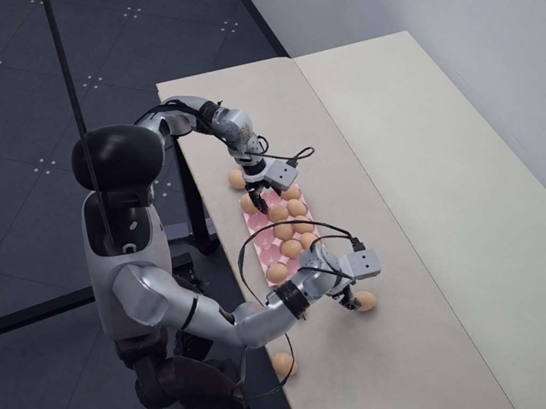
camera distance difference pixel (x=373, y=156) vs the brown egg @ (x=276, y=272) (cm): 24
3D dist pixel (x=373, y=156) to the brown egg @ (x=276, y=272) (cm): 43
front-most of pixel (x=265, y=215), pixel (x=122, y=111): pixel (x=265, y=215)
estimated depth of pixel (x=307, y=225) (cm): 142
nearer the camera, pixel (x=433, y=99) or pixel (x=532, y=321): pixel (x=532, y=321)
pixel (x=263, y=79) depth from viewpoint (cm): 175
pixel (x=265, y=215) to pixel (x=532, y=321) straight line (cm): 60
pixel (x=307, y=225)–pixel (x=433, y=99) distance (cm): 55
